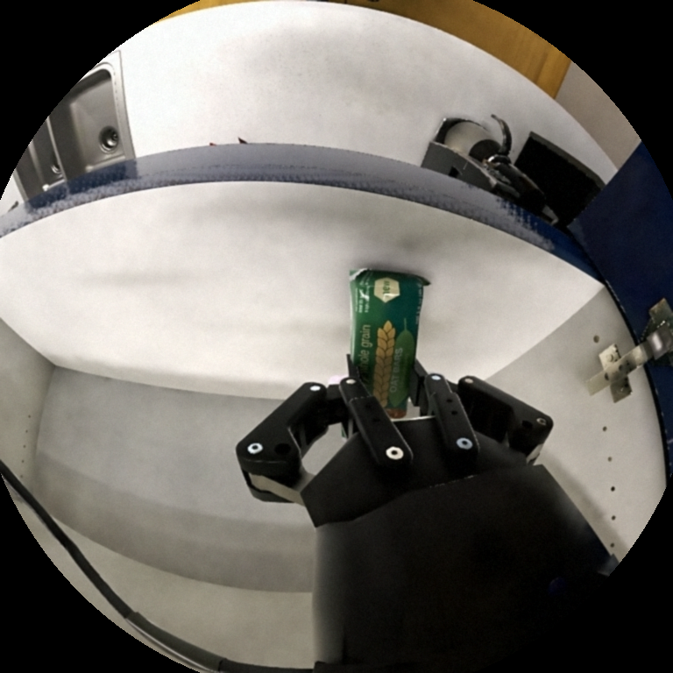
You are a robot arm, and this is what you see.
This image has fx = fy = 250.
Looking through the camera, the green packet located at x=390, y=325 is about 13.7 centimeters away.
Comparing the spot at pixel x=296, y=330 with the spot at pixel x=386, y=144, the nearer to the camera is the spot at pixel x=296, y=330.
The straight-line distance between the green packet located at x=390, y=325 and the spot at pixel x=558, y=204 is 68.6 centimeters.
The spot at pixel x=93, y=442 and the spot at pixel x=387, y=339 sit about 50.0 centimeters from each other.
The segment joining the spot at pixel x=298, y=511 and the spot at pixel x=481, y=431 has a length of 29.7 centimeters.
